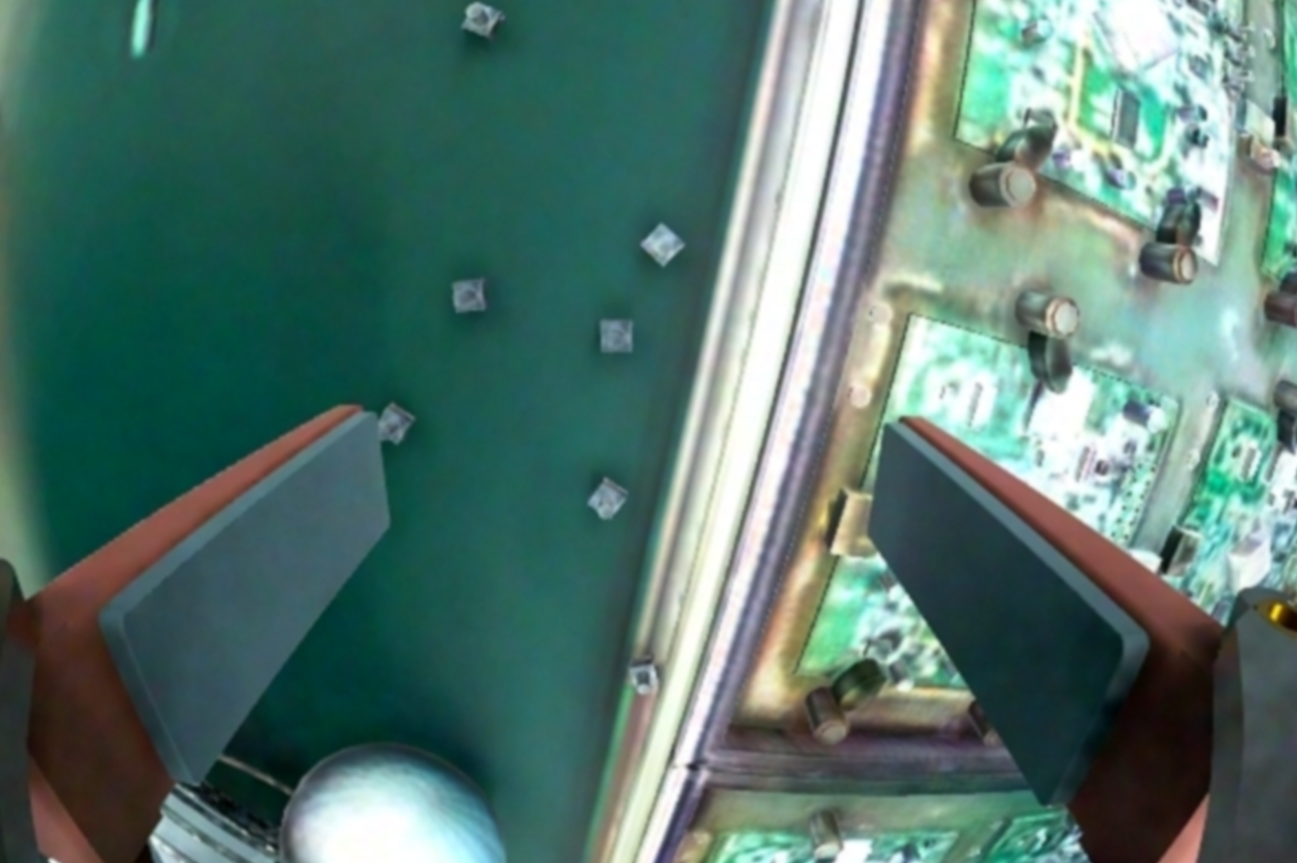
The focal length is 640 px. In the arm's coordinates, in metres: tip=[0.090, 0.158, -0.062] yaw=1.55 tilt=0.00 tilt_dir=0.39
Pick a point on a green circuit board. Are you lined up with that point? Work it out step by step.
Green circuit board: at (1062, 53)
Spot straight below the gripper: (631, 404)
Gap right in the picture ≈ 0.101 m
Gap up in the picture ≈ 0.093 m
Picture right, in the arm's axes = (cos(yaw), sin(yaw)) = (cos(1.55), sin(1.55)) = (0.021, 1.000)
Picture up, in the arm's axes = (-sin(yaw), cos(yaw)) = (-1.000, 0.021)
Move = gap right × picture right + gap up × picture up = 0.101 × (0.021, 1.000) + 0.093 × (-1.000, 0.021) = (-0.091, 0.103) m
Target = tip + move = (0.090, 0.158) + (-0.091, 0.103) = (-0.001, 0.261) m
Length of the move = √((-0.091)² + 0.103²) = 0.137 m
Lined up (within 0.02 m)? 0.137 ≥ 0.02, so no
